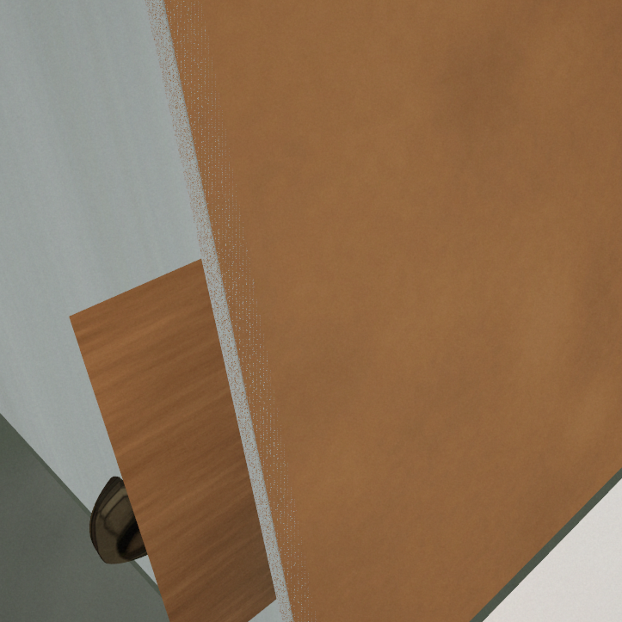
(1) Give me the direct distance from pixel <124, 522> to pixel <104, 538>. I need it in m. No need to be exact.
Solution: 0.1
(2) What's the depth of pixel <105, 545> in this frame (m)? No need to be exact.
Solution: 2.4
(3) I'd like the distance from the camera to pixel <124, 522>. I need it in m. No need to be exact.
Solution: 2.3
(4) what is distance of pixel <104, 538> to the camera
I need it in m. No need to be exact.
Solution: 2.4
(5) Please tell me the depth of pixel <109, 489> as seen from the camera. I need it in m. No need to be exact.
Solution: 2.5
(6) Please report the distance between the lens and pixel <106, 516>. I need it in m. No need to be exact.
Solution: 2.4
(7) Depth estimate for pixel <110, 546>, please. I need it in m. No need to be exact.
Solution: 2.3
